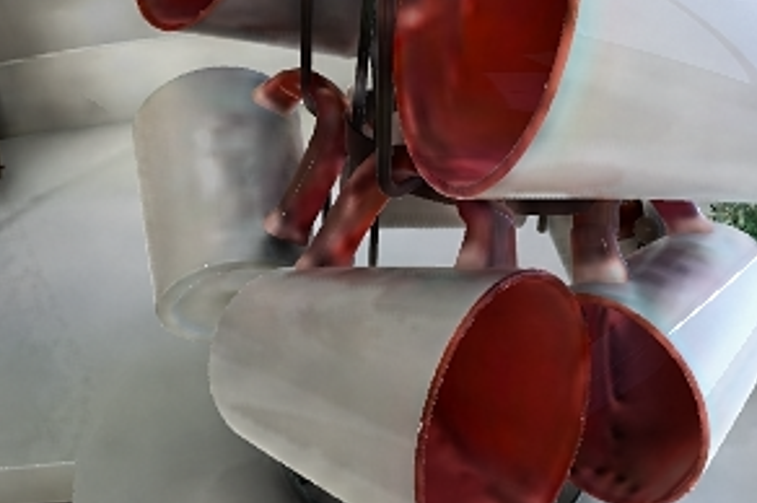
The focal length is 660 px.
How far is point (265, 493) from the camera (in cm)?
35.3
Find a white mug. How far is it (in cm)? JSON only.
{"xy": [486, 351], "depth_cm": 23.4}
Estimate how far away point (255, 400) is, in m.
0.213
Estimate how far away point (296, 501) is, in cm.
34.9
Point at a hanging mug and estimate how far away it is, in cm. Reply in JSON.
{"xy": [224, 187], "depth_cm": 26.9}
